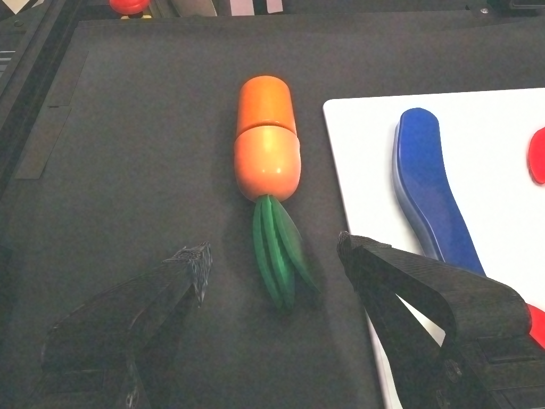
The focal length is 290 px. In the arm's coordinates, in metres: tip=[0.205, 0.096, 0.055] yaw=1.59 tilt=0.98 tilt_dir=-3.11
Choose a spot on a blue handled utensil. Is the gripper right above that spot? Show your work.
Blue handled utensil: pixel (436, 214)
Where the gripper would land: (274, 246)
Gap right in the image ≈ 0.087 m
Gap up in the image ≈ 0.010 m
Image right, in the arm's axes = (cos(yaw), sin(yaw)) = (cos(1.59), sin(1.59)) = (-0.019, 1.000)
Image up, in the arm's axes = (-sin(yaw), cos(yaw)) = (-1.000, -0.019)
Move = gap right × image right + gap up × image up = 0.087 × (-0.019, 1.000) + 0.010 × (-1.000, -0.019) = (-0.012, 0.087) m
New position = tip + move = (0.205, 0.096) + (-0.012, 0.087) = (0.193, 0.183) m
Distance to move = √((-0.012)² + 0.087²) = 0.088 m
Lined up (within 0.02 m)? 0.088 ≥ 0.02, so no
